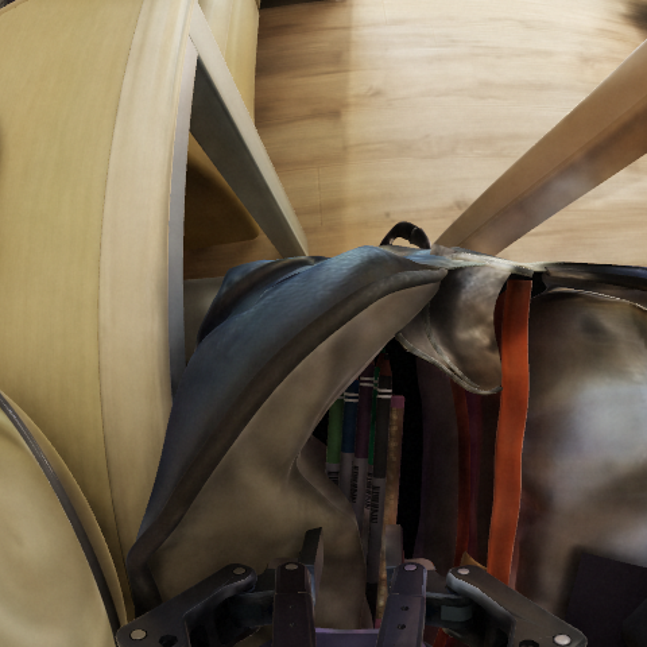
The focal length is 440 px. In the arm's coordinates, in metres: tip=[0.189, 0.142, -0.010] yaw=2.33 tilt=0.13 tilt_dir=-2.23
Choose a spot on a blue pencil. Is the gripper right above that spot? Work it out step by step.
Blue pencil: at (351, 405)
Spot straight below the gripper: (355, 529)
Gap right in the picture ~ -0.003 m
Gap up in the picture ~ 0.064 m
Picture right, in the arm's axes = (cos(yaw), sin(yaw)) = (cos(2.33), sin(2.33)) = (-0.688, 0.725)
Picture up, in the arm's axes = (-sin(yaw), cos(yaw)) = (-0.725, -0.688)
Move = gap right * picture right + gap up * picture up = -0.003 * (-0.688, 0.725) + 0.064 * (-0.725, -0.688) = (-0.044, -0.046) m
Target = tip + move = (0.189, 0.142) + (-0.044, -0.046) = (0.145, 0.096) m
Length of the move = sqrt((-0.044)**2 + (-0.046)**2) = 0.064 m
Lined up (within 0.02 m)? 0.064 >= 0.02, so no
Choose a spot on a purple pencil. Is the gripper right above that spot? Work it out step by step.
Purple pencil: at (359, 461)
Spot straight below the gripper: (355, 529)
Gap right in the picture ~ 0.001 m
Gap up in the picture ~ 0.033 m
Picture right, in the arm's axes = (cos(yaw), sin(yaw)) = (cos(2.33), sin(2.33)) = (-0.688, 0.725)
Picture up, in the arm's axes = (-sin(yaw), cos(yaw)) = (-0.725, -0.688)
Move = gap right * picture right + gap up * picture up = 0.001 * (-0.688, 0.725) + 0.033 * (-0.725, -0.688) = (-0.025, -0.022) m
Target = tip + move = (0.189, 0.142) + (-0.025, -0.022) = (0.164, 0.120) m
Length of the move = sqrt((-0.025)**2 + (-0.022)**2) = 0.033 m
Lined up (within 0.02 m)? 0.033 >= 0.02, so no
